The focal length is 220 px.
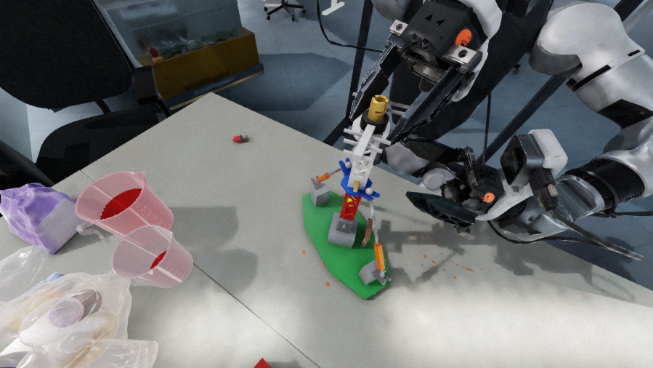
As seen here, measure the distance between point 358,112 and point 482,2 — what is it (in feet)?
0.372

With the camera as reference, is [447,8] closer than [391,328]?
Yes

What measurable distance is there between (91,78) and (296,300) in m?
1.320

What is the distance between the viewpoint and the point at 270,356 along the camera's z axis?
12.30 inches

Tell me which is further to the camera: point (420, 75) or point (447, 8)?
point (420, 75)

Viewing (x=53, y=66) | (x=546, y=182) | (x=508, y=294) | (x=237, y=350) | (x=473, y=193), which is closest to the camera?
(x=546, y=182)

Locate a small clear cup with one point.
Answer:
(147, 246)

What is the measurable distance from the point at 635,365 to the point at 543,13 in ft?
1.745

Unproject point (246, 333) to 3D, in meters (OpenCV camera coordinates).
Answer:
(-0.126, 0.230, 0.326)

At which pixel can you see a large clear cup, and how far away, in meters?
[108, 201], 0.364 meters

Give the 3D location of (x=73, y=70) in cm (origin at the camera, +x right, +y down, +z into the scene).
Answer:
(-108.7, -48.3, 86.5)

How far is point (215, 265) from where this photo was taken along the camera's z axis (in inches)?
14.98

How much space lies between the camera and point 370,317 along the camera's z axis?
0.356 metres

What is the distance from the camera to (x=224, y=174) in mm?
502

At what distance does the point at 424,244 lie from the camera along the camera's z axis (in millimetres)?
439

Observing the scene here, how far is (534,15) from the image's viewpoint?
0.347m

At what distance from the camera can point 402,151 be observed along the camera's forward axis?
66.0 cm

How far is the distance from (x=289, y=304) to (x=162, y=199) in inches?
13.80

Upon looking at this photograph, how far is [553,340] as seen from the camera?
1.187ft
